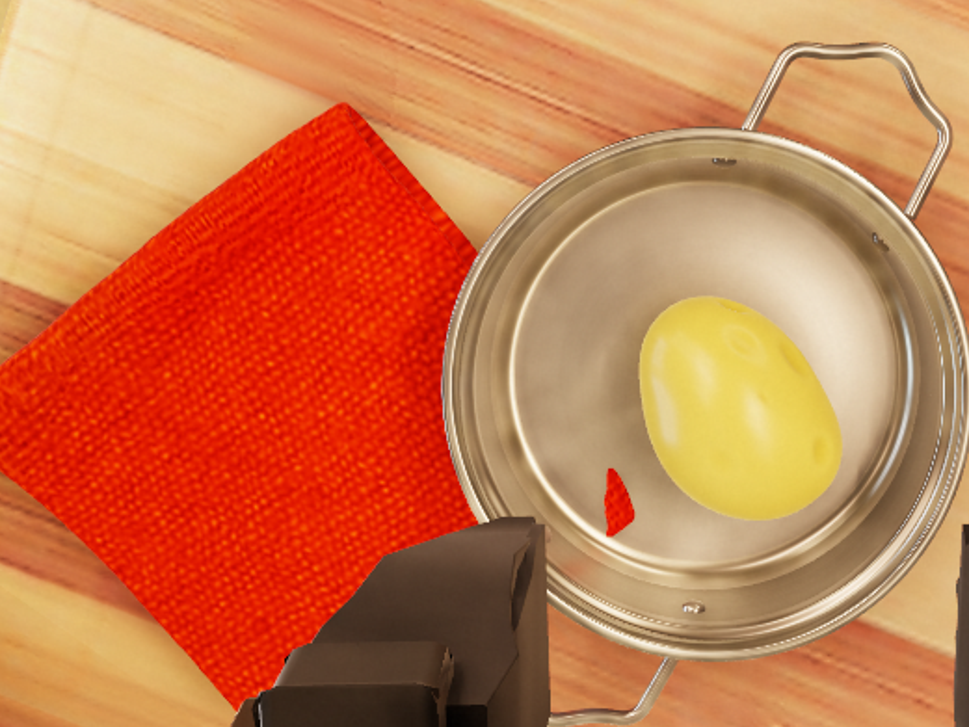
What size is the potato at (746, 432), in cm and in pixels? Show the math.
True size ≈ 4.4 cm
Edge pixels: (675, 305), (791, 514)
Size in pixels = √((791 - 675)² + (514 - 305)²) = 239 px
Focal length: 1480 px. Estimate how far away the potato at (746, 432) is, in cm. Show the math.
Depth = focal length × true size / size in pixels = 1480 × 4.4 / 239 = 27.2 cm
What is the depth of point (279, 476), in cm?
30.4
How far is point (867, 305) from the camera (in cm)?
29.7
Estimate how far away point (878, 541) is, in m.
0.283
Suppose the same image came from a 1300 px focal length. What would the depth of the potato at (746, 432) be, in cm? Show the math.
Depth = focal length × true size / size in pixels = 1300 × 4.4 / 239 = 23.9 cm
